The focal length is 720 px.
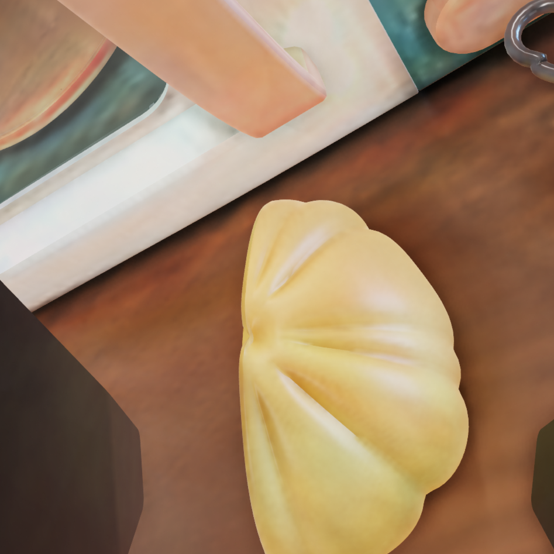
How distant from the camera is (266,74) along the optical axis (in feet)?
0.39

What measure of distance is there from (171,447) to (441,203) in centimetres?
7.9

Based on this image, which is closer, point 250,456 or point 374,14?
point 250,456

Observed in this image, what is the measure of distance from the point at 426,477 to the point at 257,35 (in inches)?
2.77

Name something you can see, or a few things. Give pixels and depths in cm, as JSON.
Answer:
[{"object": "yellow toy food", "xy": [339, 315], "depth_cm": 10.1}]

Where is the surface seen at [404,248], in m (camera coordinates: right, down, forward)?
(0.027, -0.006, 0.149)

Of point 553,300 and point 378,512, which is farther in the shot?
point 553,300

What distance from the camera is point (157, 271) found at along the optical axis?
0.592 ft

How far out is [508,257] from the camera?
138 millimetres

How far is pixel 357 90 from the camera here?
0.484 ft

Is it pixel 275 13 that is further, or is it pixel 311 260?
pixel 275 13

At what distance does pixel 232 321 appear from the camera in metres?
0.16

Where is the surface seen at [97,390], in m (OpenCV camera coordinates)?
(-0.019, 0.012, 0.077)

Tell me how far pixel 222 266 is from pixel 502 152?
0.07m

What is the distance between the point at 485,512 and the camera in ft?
0.41

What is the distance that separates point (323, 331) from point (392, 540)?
0.03 m

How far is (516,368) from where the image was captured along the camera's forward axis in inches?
5.14

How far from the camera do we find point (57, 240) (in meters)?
0.17
